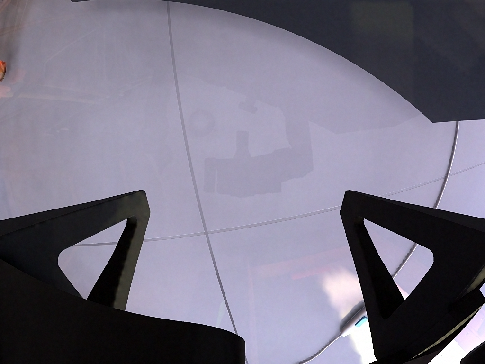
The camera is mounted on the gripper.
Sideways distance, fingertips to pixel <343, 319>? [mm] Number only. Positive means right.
153
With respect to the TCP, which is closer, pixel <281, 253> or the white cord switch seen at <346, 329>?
pixel <281, 253>
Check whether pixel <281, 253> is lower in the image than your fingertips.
yes
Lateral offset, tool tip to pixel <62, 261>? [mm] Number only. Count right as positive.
-295
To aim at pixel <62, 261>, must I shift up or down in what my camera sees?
down
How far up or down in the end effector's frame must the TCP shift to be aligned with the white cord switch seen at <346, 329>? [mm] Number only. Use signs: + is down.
257
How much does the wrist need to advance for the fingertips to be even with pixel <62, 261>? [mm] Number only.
64
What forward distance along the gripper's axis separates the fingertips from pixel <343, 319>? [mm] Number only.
40
